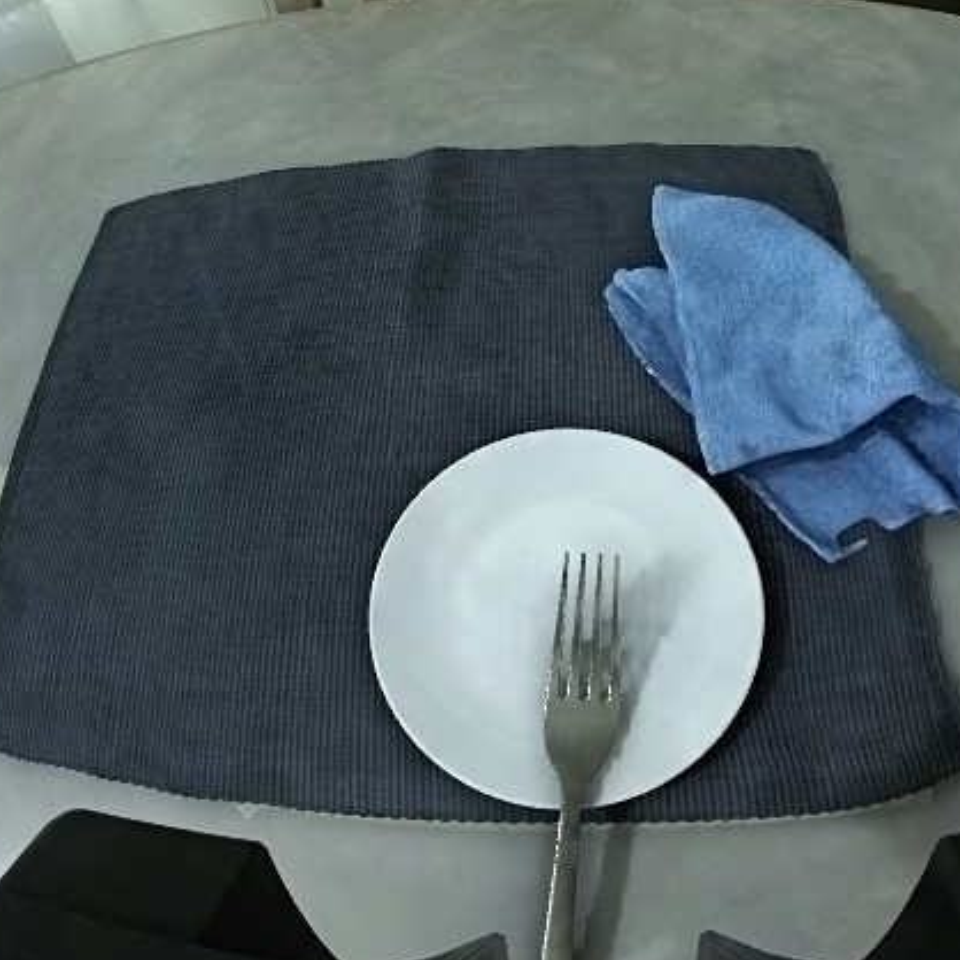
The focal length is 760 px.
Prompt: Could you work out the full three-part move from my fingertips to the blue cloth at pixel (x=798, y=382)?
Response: right 2.9 in, up 3.6 in and forward 6.8 in

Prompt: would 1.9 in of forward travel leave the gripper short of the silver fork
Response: yes

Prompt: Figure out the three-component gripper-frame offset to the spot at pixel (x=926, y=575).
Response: right 5.0 in, up 0.8 in and forward 5.9 in

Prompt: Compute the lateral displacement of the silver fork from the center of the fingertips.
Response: left 0.2 in

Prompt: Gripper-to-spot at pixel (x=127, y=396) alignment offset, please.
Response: left 9.1 in and up 3.2 in

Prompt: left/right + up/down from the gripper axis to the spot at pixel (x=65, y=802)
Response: left 8.6 in and down 2.5 in

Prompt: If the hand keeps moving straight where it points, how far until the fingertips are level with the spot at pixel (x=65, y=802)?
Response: 3.5 in

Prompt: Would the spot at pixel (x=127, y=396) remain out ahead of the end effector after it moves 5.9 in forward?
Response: yes

